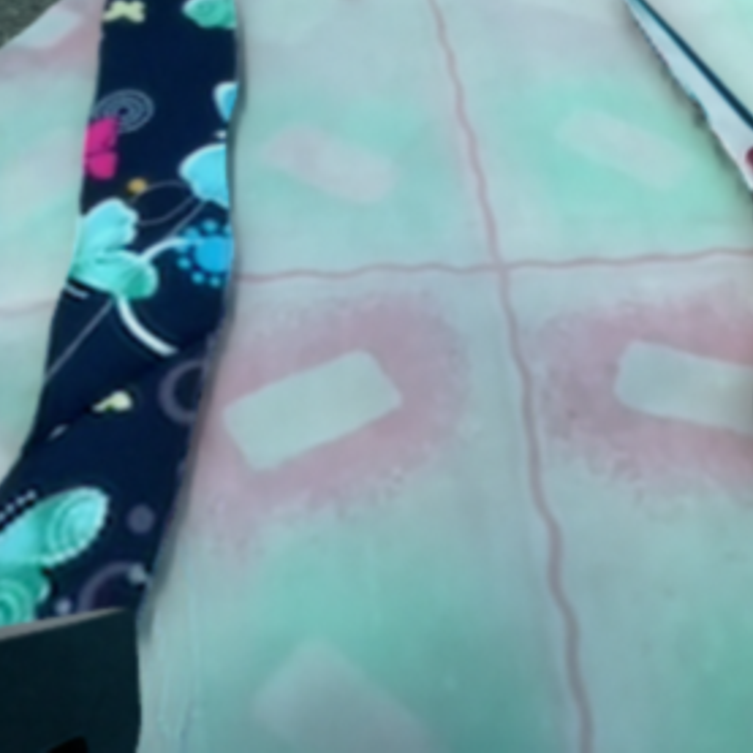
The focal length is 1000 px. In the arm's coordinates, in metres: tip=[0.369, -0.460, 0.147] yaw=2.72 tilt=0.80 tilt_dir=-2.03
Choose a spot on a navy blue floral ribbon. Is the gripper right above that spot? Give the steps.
Navy blue floral ribbon: at (142, 289)
Spot straight below the gripper: below the picture
Gap right in the picture ≈ -0.077 m
Gap up in the picture ≈ 0.120 m
Picture right, in the arm's axes = (cos(yaw), sin(yaw)) = (cos(2.72), sin(2.72)) = (-0.912, 0.409)
Picture up, in the arm's axes = (-sin(yaw), cos(yaw)) = (-0.409, -0.912)
Move = gap right · picture right + gap up · picture up = -0.077 · (-0.912, 0.409) + 0.120 · (-0.409, -0.912) = (0.021, -0.141) m
New position = tip + move = (0.369, -0.460) + (0.021, -0.141) = (0.390, -0.601) m
Distance to move = √(0.021² + (-0.141)²) = 0.143 m
Lined up (within 0.02 m)? 0.143 ≥ 0.02, so no
